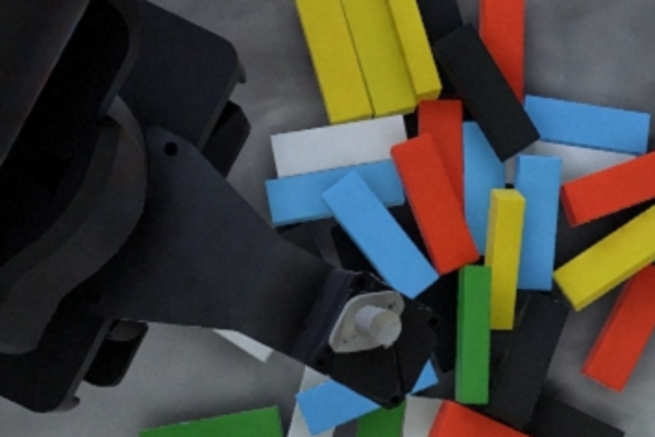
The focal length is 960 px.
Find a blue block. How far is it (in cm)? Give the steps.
Location: (378, 241)
Opposite edges: (337, 183), (421, 290)
Span in pixels = sqrt((421 - 337)**2 + (290 - 183)**2) = 136 px
Real span ~ 5.0 cm
Distance from the camera = focal length * real span / span in pixels = 960 * 5.0 / 136 = 35.3 cm
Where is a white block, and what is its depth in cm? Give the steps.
Location: (359, 143)
Opposite edges: (273, 157), (406, 135)
Span in pixels = sqrt((406 - 273)**2 + (157 - 135)**2) = 135 px
Real span ~ 5.1 cm
Distance from the camera = focal length * real span / span in pixels = 960 * 5.1 / 135 = 36.3 cm
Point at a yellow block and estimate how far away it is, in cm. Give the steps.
Location: (502, 215)
Opposite edges: (494, 329), (508, 189)
Span in pixels = sqrt((508 - 494)**2 + (329 - 189)**2) = 141 px
Real span ~ 5.3 cm
Distance from the camera = focal length * real span / span in pixels = 960 * 5.3 / 141 = 36.1 cm
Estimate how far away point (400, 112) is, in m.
0.37
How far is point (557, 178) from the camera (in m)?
0.37
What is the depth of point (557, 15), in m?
0.39
